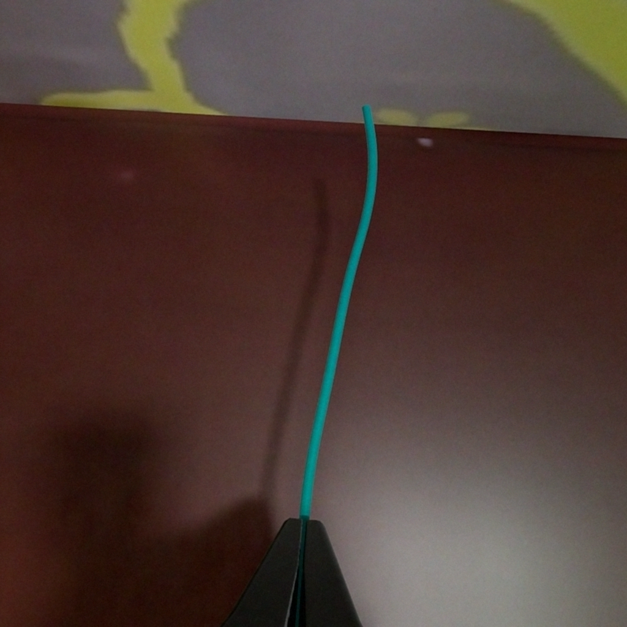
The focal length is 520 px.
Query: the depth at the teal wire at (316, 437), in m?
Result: Somewhere near 0.113 meters.
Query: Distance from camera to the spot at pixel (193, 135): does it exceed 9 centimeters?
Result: Yep
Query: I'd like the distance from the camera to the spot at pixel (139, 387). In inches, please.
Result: Somewhere near 6.3 inches.
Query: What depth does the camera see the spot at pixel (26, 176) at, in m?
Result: Close to 0.188 meters.
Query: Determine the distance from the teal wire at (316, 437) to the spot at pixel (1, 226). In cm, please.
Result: About 13.9 centimeters.
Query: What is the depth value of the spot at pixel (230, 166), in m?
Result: Its depth is about 0.190 meters.
